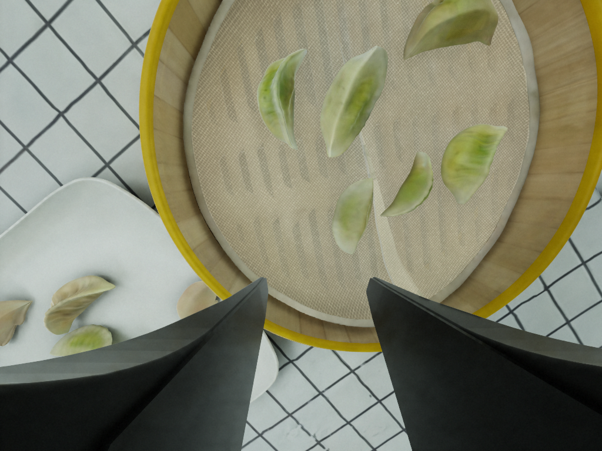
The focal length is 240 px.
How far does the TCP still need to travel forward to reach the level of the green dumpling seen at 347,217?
61 mm
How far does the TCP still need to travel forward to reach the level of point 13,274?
56 mm
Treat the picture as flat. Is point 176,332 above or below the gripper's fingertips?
below
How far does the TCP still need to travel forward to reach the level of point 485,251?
57 mm
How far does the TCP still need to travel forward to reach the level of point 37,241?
70 mm
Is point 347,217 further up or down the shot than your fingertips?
up
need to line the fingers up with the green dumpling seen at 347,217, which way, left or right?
right
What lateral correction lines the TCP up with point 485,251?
right 132 mm
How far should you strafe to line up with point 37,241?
left 221 mm
